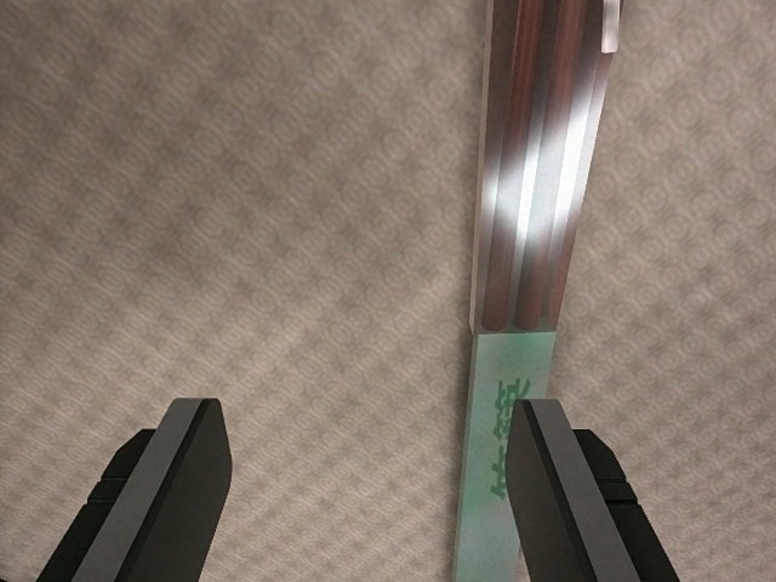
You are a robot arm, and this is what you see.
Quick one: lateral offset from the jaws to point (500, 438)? Centering the tool tip on point (500, 438) calls for a sideways translation of 38 millimeters right.
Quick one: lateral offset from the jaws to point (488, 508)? Centering the tool tip on point (488, 508) calls for a sideways translation of 37 millimeters right.
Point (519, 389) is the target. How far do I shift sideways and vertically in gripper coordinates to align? The alignment correction needed for point (519, 389) in the end effector's frame is 41 millimeters right and 25 millimeters down.
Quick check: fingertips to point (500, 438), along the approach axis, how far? Depth-wise, along the approach, point (500, 438) lies in front of the fingers by 47 millimeters.
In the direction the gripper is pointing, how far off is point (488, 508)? For the fingertips to be even with point (488, 508), the arm must advance 47 millimeters.
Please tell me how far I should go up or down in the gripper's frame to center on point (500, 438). The up/down move of the end effector in its own frame that lines it up with point (500, 438) is 44 millimeters down.
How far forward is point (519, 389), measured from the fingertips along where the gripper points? The approach-axis offset between the TCP and point (519, 389) is 47 millimeters.
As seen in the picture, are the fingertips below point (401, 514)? No.
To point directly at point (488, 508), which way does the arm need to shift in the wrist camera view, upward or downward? In the camera picture, the jaws need to travel toward point (488, 508) by going down.
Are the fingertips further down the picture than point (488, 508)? No.
